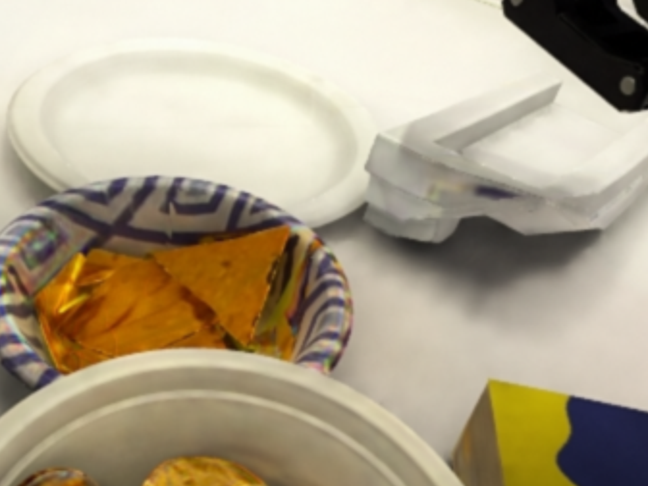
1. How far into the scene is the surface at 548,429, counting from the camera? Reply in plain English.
The distance between the camera and the surface at 548,429 comes out to 29.1 cm.
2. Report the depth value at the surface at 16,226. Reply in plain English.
The estimated depth of the surface at 16,226 from the camera is 33.0 cm.
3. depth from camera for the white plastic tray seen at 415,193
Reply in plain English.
Relative to the camera, the white plastic tray seen at 415,193 sits at a depth of 40.9 cm.
